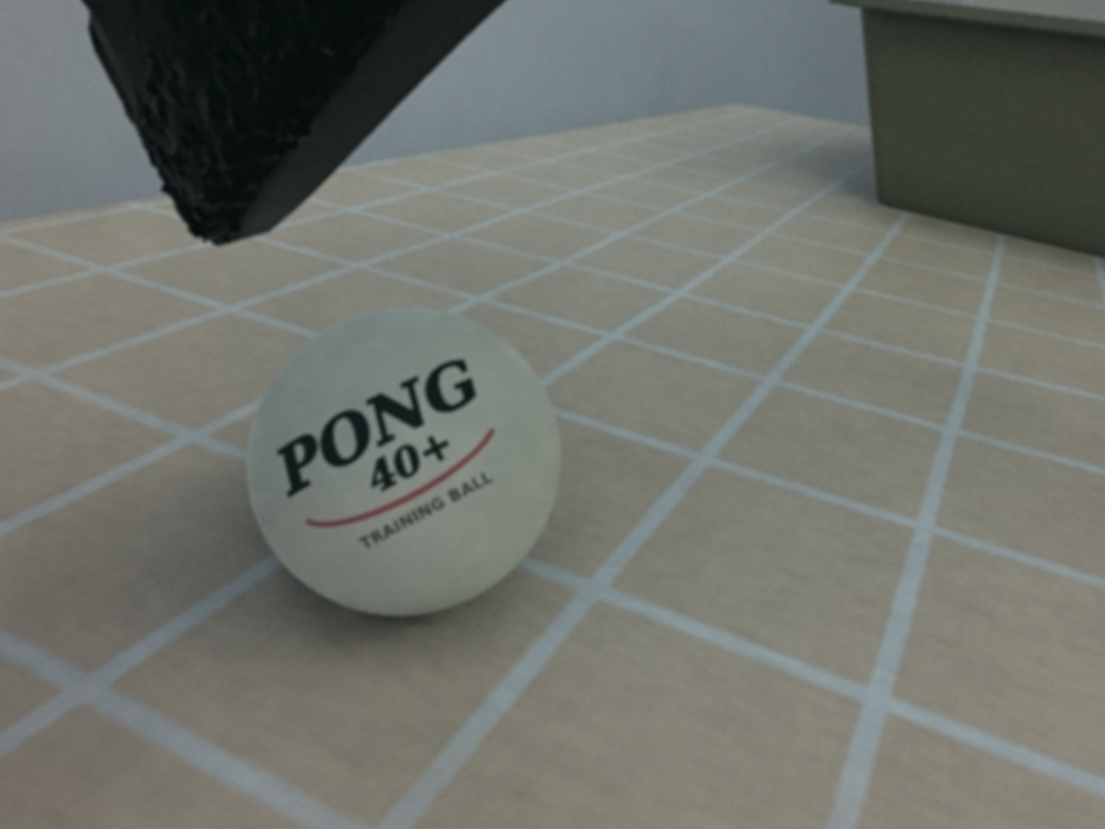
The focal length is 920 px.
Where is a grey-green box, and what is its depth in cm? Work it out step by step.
Pixel: (1067, 119)
Edge pixels: (1024, 241), (1050, 15)
Apparent size = √((1050 − 1024)² + (241 − 15)²) = 227 px
Real size ≈ 9.5 cm
Distance = focal length × real size / apparent size = 920 × 9.5 / 227 = 38.5 cm
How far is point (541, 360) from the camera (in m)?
0.211
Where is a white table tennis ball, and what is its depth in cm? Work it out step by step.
Pixel: (413, 401)
Edge pixels: (247, 461), (559, 461)
Apparent size = 559 − 247 = 312 px
Real size ≈ 3.7 cm
Distance = focal length × real size / apparent size = 920 × 3.7 / 312 = 10.9 cm
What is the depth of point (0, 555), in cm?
12.4
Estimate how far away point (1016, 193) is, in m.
0.395
